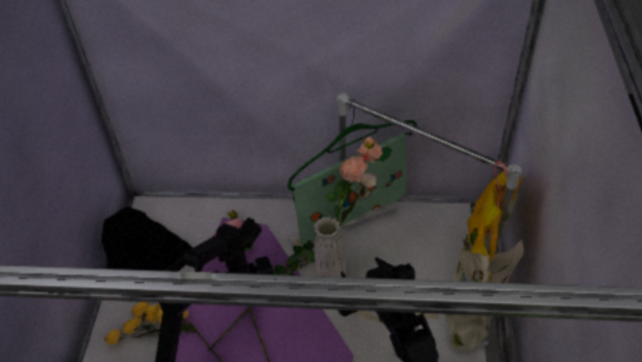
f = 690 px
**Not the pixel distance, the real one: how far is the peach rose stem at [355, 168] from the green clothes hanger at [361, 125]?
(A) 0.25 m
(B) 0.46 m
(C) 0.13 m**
(C)

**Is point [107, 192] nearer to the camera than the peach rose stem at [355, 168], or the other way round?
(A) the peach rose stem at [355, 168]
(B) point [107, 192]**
(A)

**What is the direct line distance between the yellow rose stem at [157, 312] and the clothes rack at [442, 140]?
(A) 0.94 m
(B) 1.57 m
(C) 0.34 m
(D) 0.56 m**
(A)

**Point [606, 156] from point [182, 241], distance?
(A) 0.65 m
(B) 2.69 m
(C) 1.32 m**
(C)

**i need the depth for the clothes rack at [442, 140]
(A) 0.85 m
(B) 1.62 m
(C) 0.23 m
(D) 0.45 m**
(B)

